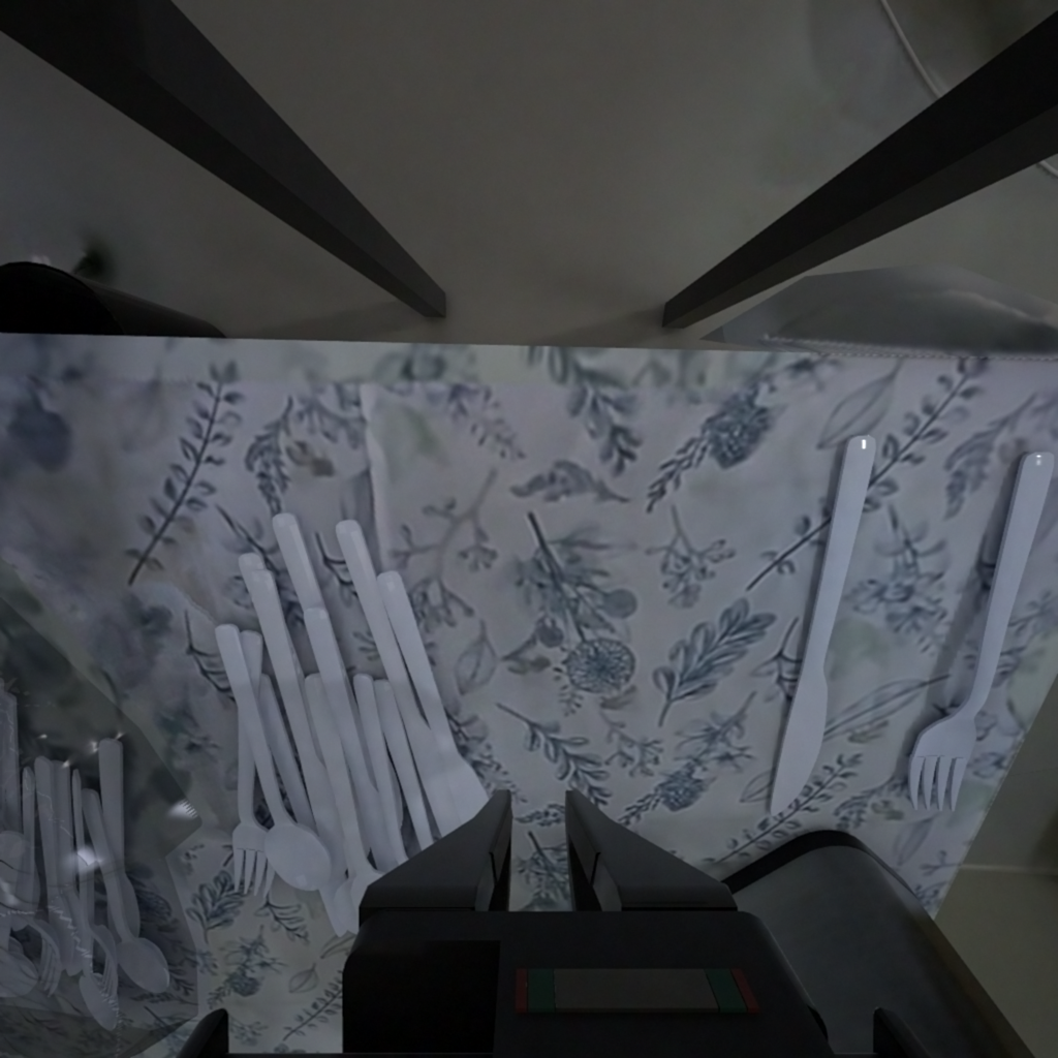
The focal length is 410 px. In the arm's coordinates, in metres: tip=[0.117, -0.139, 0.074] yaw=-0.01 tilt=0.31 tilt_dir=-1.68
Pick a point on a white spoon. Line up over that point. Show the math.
White spoon: pixel (285, 853)
Where the gripper would land: (539, 712)
Gap right in the image ≈ -0.131 m
Gap up in the image ≈ -0.087 m
Image right, in the arm's axes = (cos(yaw), sin(yaw)) = (cos(-0.01), sin(-0.01)) = (1.000, -0.010)
Image up, in the arm's axes = (-sin(yaw), cos(yaw)) = (0.010, 1.000)
Move = gap right × image right + gap up × image up = -0.131 × (1.000, -0.010) + (-0.087) × (0.010, 1.000) = (-0.132, -0.086) m
Target = tip + move = (0.117, -0.139) + (-0.132, -0.086) = (-0.015, -0.225) m
Distance to move = √((-0.132)² + (-0.086)²) = 0.158 m
Lined up already (within 0.02 m)? 0.158 ≥ 0.02, so no
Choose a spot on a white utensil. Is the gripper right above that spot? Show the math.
White utensil: pixel (315, 629)
Where the gripper would land: (539, 712)
Gap right in the image ≈ -0.091 m
Gap up in the image ≈ 0.047 m
Image right, in the arm's axes = (cos(yaw), sin(yaw)) = (cos(-0.01), sin(-0.01)) = (1.000, -0.010)
Image up, in the arm's axes = (-sin(yaw), cos(yaw)) = (0.010, 1.000)
Move = gap right × image right + gap up × image up = -0.091 × (1.000, -0.010) + 0.047 × (0.010, 1.000) = (-0.091, 0.048) m
Target = tip + move = (0.117, -0.139) + (-0.091, 0.048) = (0.026, -0.091) m
Distance to move = √((-0.091)² + 0.048²) = 0.103 m
Lined up (within 0.02 m)? 0.103 ≥ 0.02, so no
